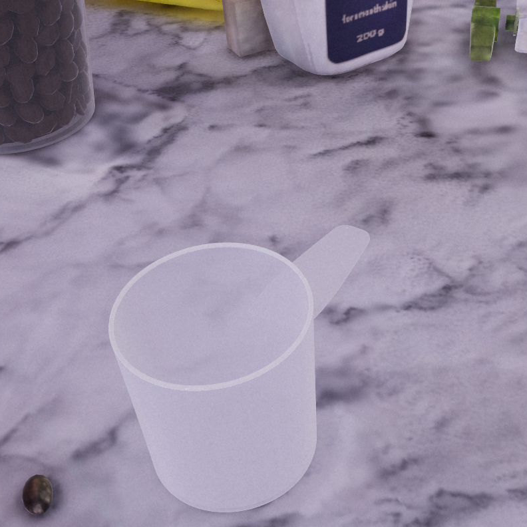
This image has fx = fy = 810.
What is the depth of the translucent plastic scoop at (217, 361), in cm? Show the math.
True size ≈ 6.5 cm
Edge pixels: (181, 500), (248, 244)
Apparent size = √((248 - 181)² + (500 - 244)²) = 265 px
Depth = focal length · true size / apparent size = 810 · 6.5 / 265 = 19.9 cm
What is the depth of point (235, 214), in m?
0.291
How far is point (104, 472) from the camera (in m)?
0.211
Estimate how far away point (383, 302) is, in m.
0.255
